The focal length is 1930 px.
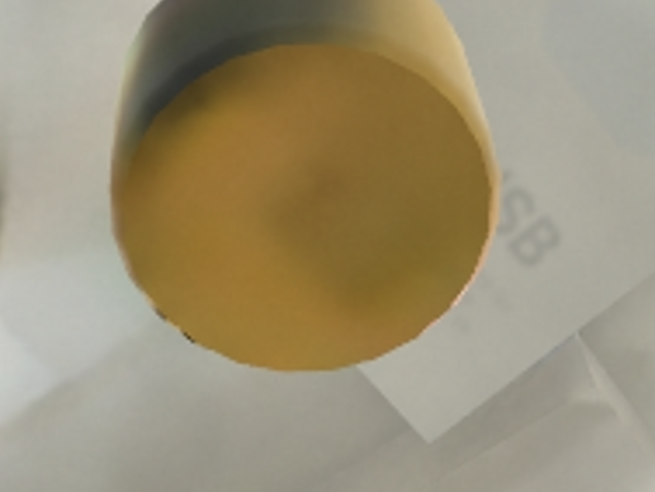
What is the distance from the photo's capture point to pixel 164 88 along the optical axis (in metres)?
0.137

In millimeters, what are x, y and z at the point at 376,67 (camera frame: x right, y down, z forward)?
(3, -13, 136)

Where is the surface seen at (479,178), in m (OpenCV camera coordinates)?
(0.011, -0.005, 0.141)

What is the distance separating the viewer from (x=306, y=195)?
14.0cm

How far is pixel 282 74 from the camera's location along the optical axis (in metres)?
0.136

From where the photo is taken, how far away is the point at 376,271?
0.144 meters

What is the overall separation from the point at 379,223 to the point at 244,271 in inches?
0.42

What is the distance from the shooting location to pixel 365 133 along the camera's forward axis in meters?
0.138

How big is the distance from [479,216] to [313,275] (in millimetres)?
13

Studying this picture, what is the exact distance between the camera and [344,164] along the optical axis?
0.139 m

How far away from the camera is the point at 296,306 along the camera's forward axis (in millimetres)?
145

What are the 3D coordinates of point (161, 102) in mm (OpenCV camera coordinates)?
(-12, -10, 137)

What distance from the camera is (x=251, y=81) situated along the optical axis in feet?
0.446

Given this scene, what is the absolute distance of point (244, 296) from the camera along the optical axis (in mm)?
144
